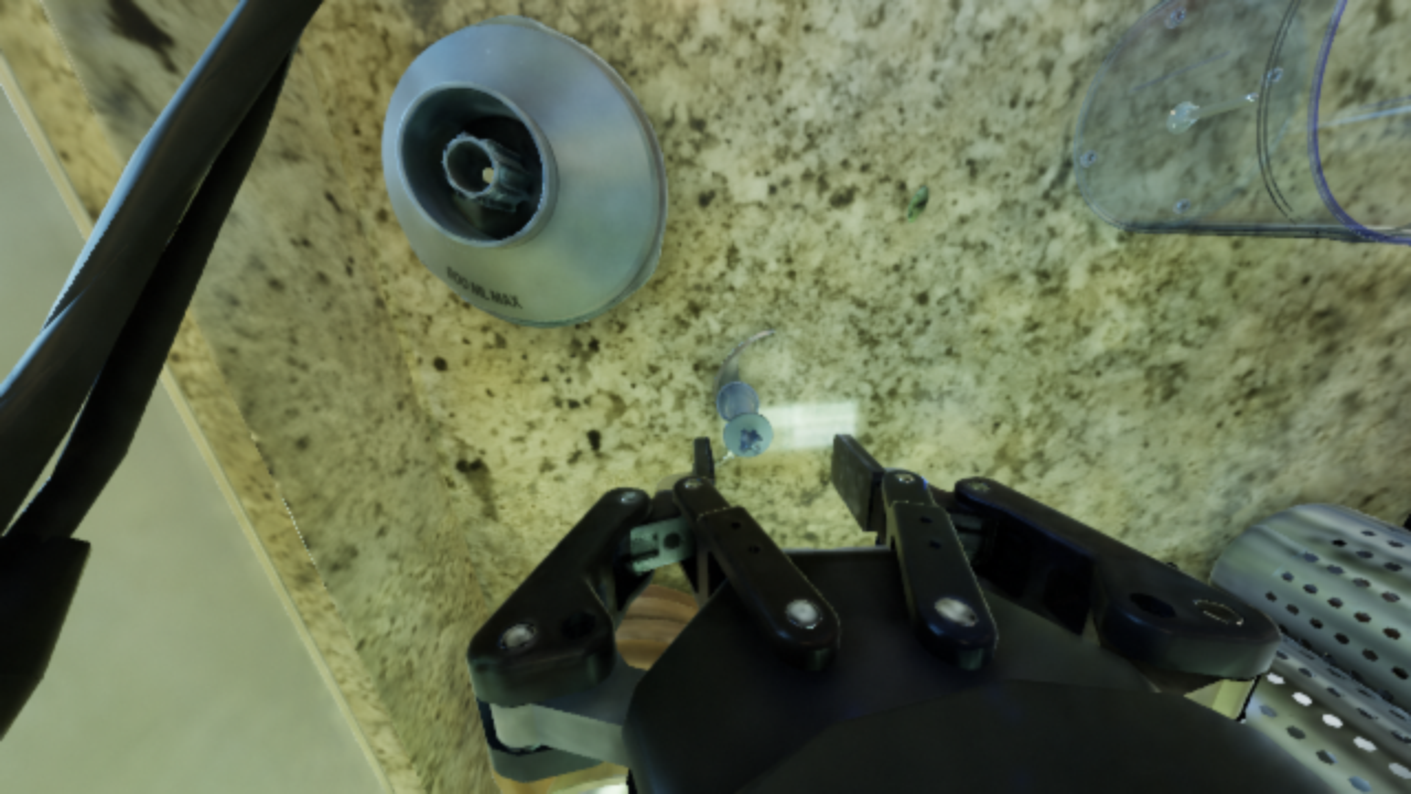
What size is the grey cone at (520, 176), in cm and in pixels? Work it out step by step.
True size ≈ 12.6 cm
Edges: (405, 234), (645, 114)
Size in pixels = √((645 - 405)² + (234 - 114)²) = 268 px
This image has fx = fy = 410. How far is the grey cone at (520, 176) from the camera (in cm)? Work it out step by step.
Depth = focal length × true size / size in pixels = 410 × 12.6 / 268 = 19.3 cm
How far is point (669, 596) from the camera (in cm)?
31.5
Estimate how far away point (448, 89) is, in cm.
14.4
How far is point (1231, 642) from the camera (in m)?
0.067
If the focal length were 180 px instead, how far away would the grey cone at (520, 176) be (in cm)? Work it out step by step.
Depth = focal length × true size / size in pixels = 180 × 12.6 / 268 = 8.5 cm
